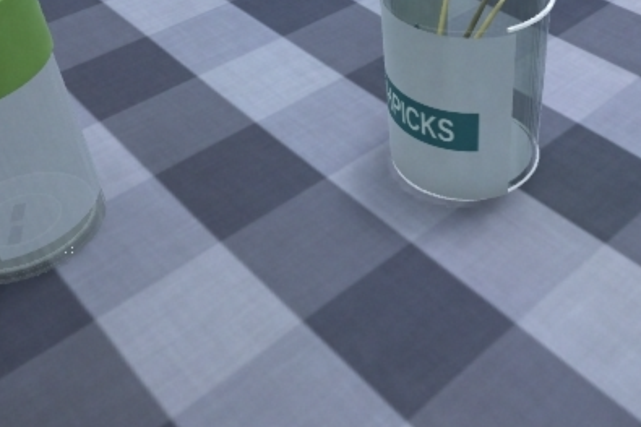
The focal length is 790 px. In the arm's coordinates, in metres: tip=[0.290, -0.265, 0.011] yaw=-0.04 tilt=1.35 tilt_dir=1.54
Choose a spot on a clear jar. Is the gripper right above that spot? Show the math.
Clear jar: at (46, 194)
Going straight down, the gripper lands: below the picture
Offset right in the picture ≈ -0.113 m
Offset up in the picture ≈ 0.100 m
Picture right, in the arm's axes = (cos(yaw), sin(yaw)) = (cos(-0.04), sin(-0.04)) = (0.999, -0.040)
Picture up, in the arm's axes = (-sin(yaw), cos(yaw)) = (0.040, 0.999)
Move = offset right × picture right + offset up × picture up = -0.113 × (0.999, -0.040) + 0.100 × (0.040, 0.999) = (-0.109, 0.104) m
New position = tip + move = (0.290, -0.265) + (-0.109, 0.104) = (0.181, -0.161) m
Distance to move = √((-0.109)² + 0.104²) = 0.151 m
Lined up (within 0.02 m)? 0.151 ≥ 0.02, so no
